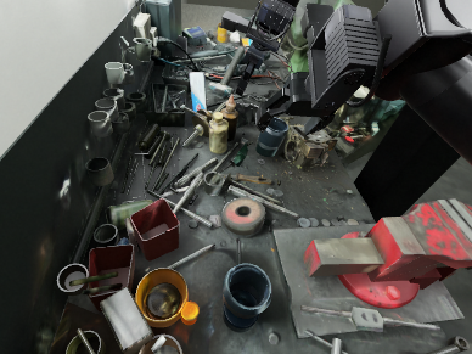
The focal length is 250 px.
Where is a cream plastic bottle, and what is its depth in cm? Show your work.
Location: (217, 135)
Opposite edges: (218, 122), (218, 154)
Span in pixels = 154 - 122 = 32 px
Physical span ~ 9.6 cm
Distance from the camera = focal length * physical span / span in pixels = 250 * 9.6 / 32 = 75.0 cm
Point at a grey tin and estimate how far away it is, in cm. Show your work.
Location: (134, 336)
Opposite edges: (113, 294), (141, 348)
Span in pixels = sqrt((141 - 113)**2 + (348 - 294)**2) = 61 px
Physical span ~ 8.5 cm
Distance from the camera = focal length * physical span / span in pixels = 250 * 8.5 / 61 = 34.8 cm
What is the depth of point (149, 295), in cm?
41.8
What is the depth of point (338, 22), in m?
0.31
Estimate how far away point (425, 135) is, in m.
0.75
